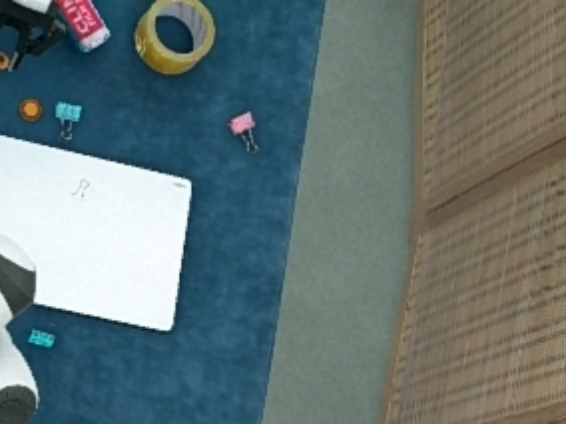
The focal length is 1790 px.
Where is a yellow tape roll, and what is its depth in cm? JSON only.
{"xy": [144, 40], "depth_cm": 248.2}
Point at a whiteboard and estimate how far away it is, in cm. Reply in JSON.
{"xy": [138, 208], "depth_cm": 247.3}
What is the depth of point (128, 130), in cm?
249.3
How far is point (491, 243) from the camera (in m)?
3.073
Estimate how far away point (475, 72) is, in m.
3.230
